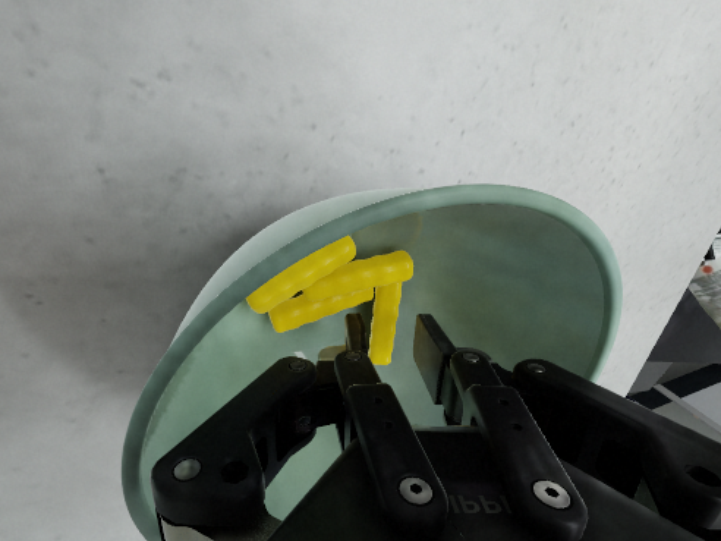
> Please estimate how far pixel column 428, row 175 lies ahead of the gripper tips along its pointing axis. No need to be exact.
0.03 m
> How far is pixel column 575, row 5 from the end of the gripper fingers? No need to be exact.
0.15 m
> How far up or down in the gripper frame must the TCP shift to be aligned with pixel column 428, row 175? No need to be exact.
up: 0.06 m
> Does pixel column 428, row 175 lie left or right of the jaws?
right
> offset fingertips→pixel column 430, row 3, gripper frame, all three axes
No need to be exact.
right: 0.01 m, up: 0.12 m, forward: 0.02 m
